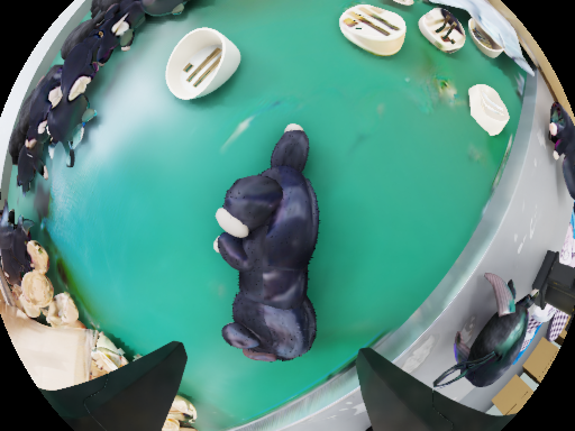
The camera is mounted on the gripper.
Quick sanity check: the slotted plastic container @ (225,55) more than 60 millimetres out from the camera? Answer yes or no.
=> yes
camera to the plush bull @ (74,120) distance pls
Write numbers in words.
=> one hundred sixteen millimetres
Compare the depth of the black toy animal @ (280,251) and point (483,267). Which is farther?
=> point (483,267)
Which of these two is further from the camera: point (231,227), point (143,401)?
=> point (231,227)
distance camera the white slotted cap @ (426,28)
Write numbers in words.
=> one hundred eleven millimetres
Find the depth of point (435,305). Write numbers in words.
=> one hundred thirty-seven millimetres
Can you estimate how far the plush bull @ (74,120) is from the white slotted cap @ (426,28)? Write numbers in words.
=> three hundred sixty millimetres
